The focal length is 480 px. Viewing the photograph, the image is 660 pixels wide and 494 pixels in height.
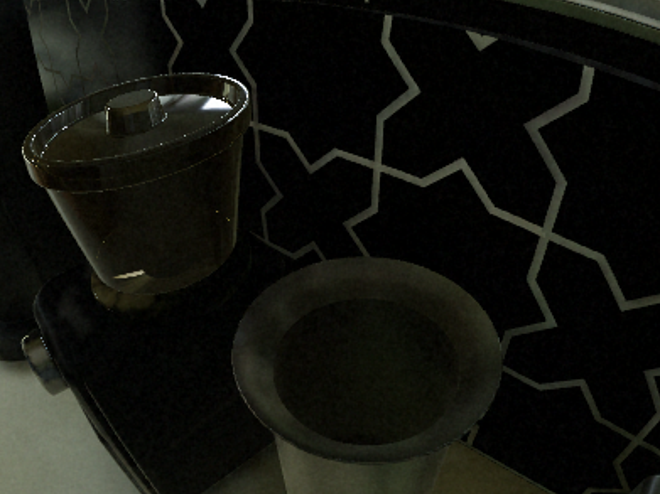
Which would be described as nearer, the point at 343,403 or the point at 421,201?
the point at 421,201

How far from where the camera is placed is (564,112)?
0.196m

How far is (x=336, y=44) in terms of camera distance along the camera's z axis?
26.3 centimetres

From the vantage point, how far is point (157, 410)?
0.258 meters

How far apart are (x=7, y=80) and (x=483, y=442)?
0.495m

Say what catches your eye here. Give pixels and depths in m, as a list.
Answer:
- coffee grinder (139, 182): 0.191 m
- metal canister (411, 380): 0.301 m

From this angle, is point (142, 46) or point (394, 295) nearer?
point (394, 295)

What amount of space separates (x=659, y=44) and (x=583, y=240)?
0.346ft

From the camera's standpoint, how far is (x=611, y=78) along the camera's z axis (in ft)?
0.571

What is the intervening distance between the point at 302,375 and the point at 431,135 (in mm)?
162

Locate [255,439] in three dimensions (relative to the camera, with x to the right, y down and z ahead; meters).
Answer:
(-0.058, 0.146, 0.345)

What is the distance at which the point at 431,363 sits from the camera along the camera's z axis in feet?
0.905

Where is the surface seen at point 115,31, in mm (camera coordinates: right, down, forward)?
(-210, -215, 411)

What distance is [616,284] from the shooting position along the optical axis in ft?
0.706

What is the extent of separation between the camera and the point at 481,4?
7.63 inches

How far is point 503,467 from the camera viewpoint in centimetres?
34.5

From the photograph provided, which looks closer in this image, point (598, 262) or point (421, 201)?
point (598, 262)

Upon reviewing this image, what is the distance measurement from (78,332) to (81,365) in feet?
0.084
